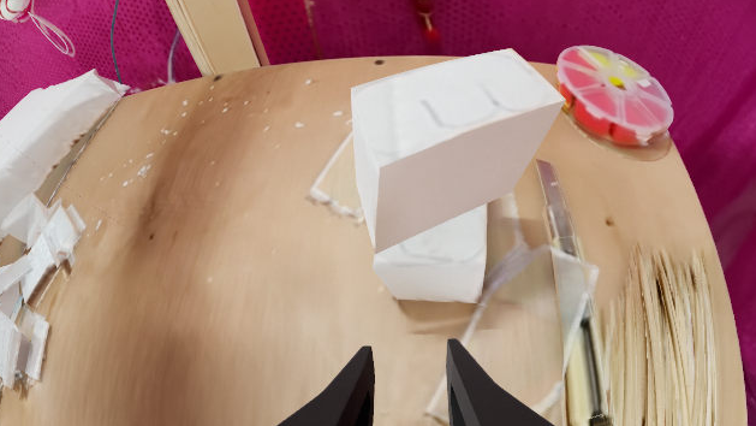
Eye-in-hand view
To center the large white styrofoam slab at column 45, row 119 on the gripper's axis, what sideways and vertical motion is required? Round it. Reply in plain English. To line the gripper up with the large white styrofoam slab at column 45, row 119 in its own frame, it should move 36 cm to the left and 10 cm up.
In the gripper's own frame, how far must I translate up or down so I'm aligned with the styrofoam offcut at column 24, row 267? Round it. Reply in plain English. The TCP, moving up or down in the gripper frame to center on the styrofoam offcut at column 24, row 267, needs to go 2 cm down.
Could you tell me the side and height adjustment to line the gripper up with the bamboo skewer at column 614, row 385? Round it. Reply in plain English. Roughly 11 cm to the right and 6 cm down.
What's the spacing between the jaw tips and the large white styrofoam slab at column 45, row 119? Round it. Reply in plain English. Estimated at 40 cm.
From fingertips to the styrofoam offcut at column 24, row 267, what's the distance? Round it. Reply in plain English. Approximately 34 cm.
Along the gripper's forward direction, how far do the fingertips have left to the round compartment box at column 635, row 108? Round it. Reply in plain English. Roughly 16 cm.
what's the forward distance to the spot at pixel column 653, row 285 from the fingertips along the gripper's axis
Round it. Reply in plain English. 7 cm.
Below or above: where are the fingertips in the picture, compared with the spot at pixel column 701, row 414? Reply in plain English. The fingertips appear above the spot at pixel column 701, row 414 in the picture.
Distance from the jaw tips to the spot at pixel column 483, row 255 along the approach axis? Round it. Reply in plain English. Close to 4 cm.
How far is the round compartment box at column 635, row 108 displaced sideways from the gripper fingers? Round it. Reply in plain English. For the round compartment box at column 635, row 108: 17 cm to the right.
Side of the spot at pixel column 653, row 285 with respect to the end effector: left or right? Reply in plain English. Right for the spot at pixel column 653, row 285.
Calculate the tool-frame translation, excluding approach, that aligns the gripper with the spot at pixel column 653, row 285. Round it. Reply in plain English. The sideways and vertical offset from the gripper's axis to the spot at pixel column 653, row 285 is 15 cm to the right and 2 cm down.
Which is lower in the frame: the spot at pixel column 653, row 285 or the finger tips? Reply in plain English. The finger tips are lower in the frame.
